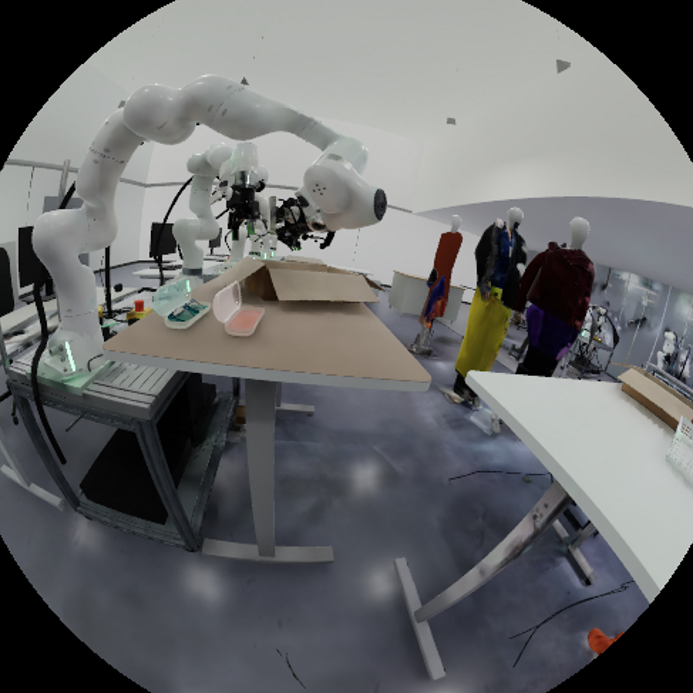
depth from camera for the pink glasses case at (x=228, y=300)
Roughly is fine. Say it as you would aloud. Fifty-six centimetres
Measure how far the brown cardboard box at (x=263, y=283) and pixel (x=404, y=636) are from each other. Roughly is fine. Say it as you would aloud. One hundred twenty-eight centimetres
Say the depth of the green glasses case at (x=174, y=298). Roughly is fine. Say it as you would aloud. Fifty-two centimetres
